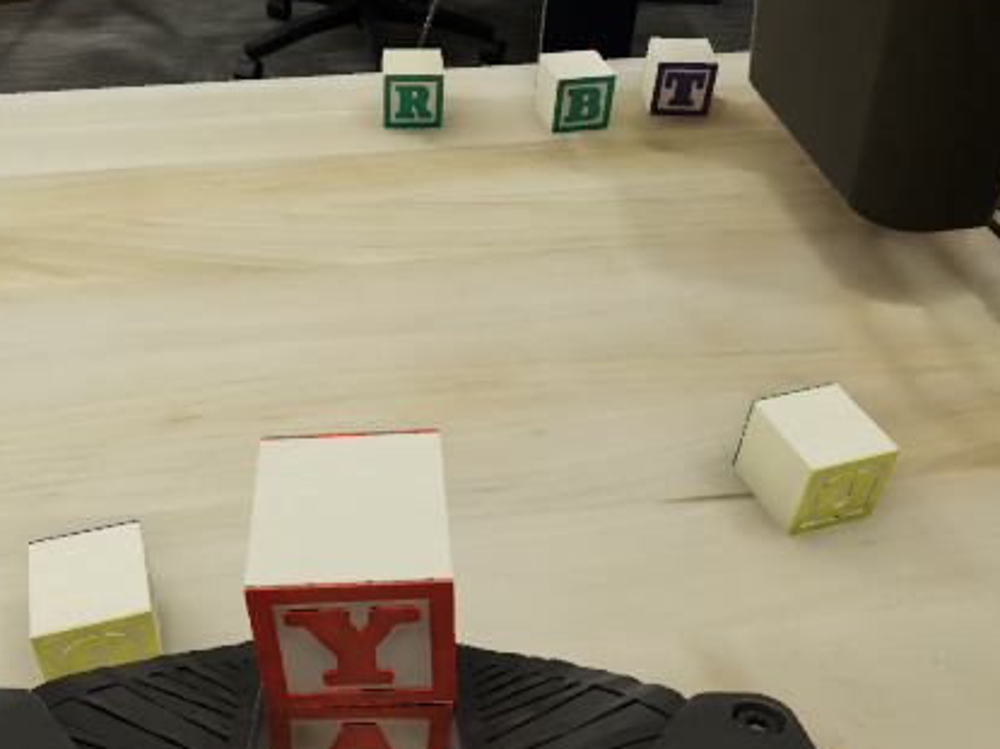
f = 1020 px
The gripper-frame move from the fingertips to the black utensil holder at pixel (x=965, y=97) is 7.9 in right, 3.2 in up and 7.0 in forward.
